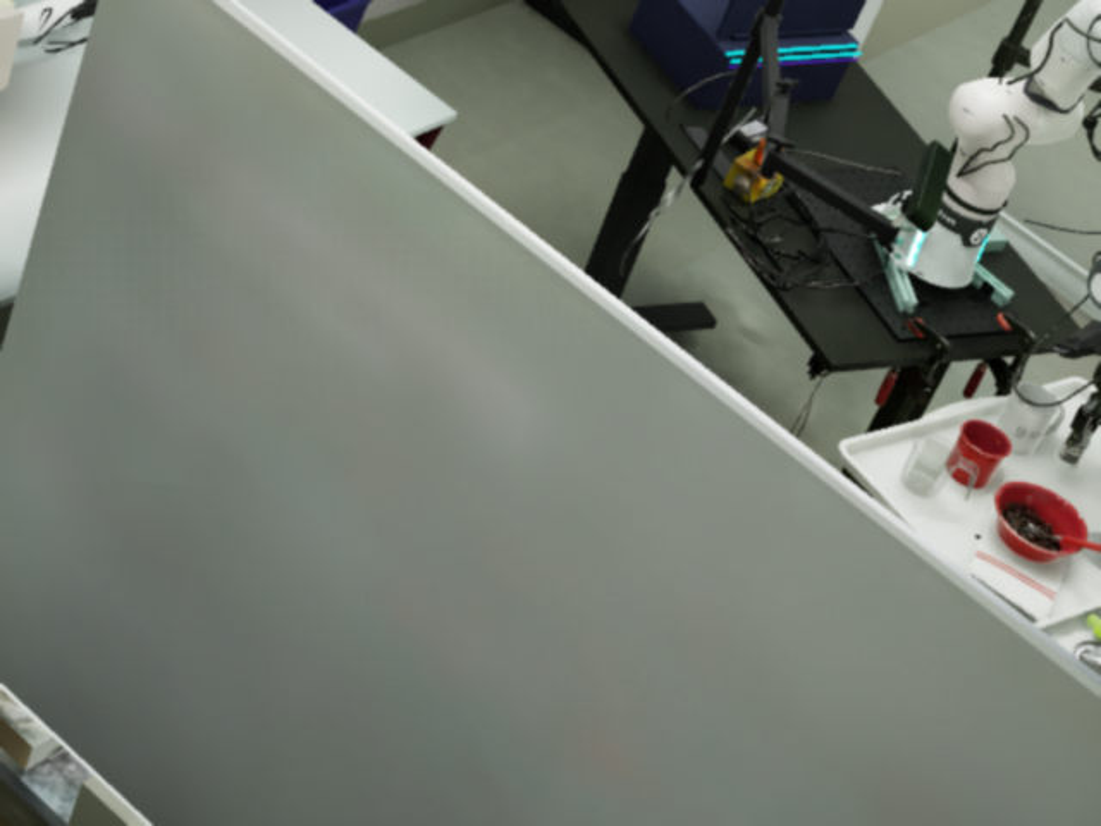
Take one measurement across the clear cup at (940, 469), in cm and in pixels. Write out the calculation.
True span ≈ 9.5 cm
Edges: (935, 495), (947, 439)
Apparent span = √((947 − 935)² + (495 − 439)²) = 57 px
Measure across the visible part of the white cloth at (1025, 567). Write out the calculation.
True span ≈ 15.3 cm
Edges: (980, 535), (1059, 591)
Apparent span = √((1059 − 980)² + (591 − 535)²) = 97 px
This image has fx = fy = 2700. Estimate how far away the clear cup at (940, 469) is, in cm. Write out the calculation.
Distance = focal length × true span / apparent span = 2700 × 9.5 / 57 = 450.0 cm
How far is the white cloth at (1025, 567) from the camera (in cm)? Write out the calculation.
Distance = focal length × true span / apparent span = 2700 × 15.3 / 97 = 425.9 cm
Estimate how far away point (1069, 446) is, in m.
4.471
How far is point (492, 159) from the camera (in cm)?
606.4
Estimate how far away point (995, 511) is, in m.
4.405
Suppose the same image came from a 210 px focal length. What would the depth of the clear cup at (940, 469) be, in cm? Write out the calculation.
Distance = focal length × true span / apparent span = 210 × 9.5 / 57 = 35.0 cm
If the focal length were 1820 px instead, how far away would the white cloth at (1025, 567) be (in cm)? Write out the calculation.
Distance = focal length × true span / apparent span = 1820 × 15.3 / 97 = 287.1 cm
